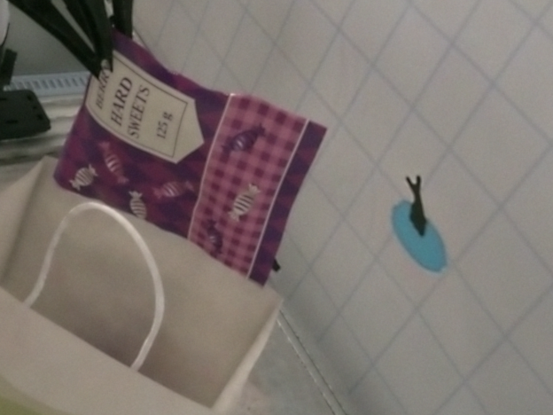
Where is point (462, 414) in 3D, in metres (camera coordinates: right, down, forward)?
(0.188, 0.208, 0.802)

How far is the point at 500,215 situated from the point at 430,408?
0.783ft

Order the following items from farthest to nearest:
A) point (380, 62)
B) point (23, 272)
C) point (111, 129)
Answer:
1. point (380, 62)
2. point (23, 272)
3. point (111, 129)

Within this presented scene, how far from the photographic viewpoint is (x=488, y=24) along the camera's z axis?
2.259 ft

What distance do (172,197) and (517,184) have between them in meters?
0.353

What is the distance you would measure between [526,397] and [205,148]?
17.71 inches

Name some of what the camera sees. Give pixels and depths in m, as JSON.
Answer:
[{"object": "purple candy bag", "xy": [252, 145], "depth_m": 0.441}]

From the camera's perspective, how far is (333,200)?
89.5 cm

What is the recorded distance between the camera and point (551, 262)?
0.687 meters

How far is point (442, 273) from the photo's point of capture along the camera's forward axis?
2.583 feet

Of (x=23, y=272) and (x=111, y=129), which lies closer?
(x=111, y=129)

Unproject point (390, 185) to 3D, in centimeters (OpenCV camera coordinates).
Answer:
(12.2, -2.4, 82.1)

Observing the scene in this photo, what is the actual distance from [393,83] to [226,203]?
1.236ft

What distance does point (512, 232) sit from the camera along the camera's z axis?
2.338 feet

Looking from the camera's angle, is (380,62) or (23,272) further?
(380,62)

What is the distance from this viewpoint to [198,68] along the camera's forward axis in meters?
1.062

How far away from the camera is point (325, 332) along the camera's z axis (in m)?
0.948

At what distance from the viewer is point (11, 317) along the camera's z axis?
0.490m
